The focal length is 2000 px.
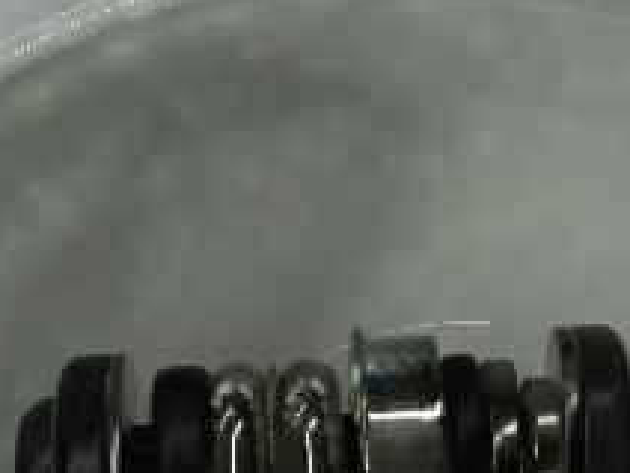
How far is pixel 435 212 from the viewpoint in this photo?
0.221m

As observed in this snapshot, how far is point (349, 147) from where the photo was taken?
0.213 metres

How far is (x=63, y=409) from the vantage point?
145 mm

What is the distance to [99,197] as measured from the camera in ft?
0.670

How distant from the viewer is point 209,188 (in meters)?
0.213

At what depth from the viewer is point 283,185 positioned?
216 mm

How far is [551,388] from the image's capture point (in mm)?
148

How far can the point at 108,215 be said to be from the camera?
20.9cm

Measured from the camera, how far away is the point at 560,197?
0.715 feet
